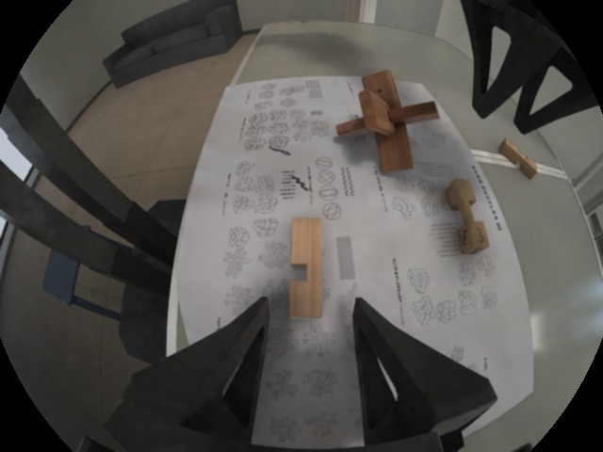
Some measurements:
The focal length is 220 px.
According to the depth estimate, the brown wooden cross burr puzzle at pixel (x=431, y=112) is 13 centimetres from the camera.
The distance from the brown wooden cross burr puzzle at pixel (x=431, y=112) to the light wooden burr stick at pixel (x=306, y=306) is 16 centimetres.
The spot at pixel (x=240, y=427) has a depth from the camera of 5 centimetres.
